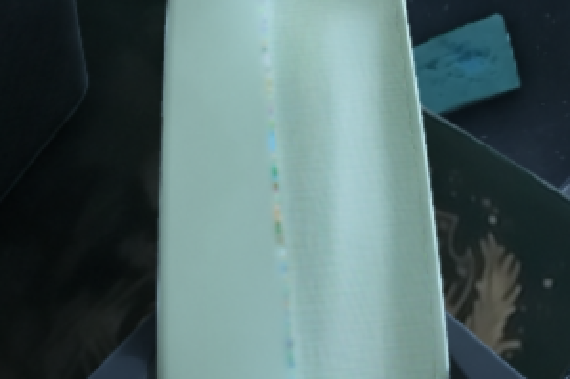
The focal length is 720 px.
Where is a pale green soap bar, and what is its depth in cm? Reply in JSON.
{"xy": [291, 196], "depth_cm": 9.3}
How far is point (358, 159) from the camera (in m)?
0.096
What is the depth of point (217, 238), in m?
0.089
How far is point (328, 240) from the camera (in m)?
0.089
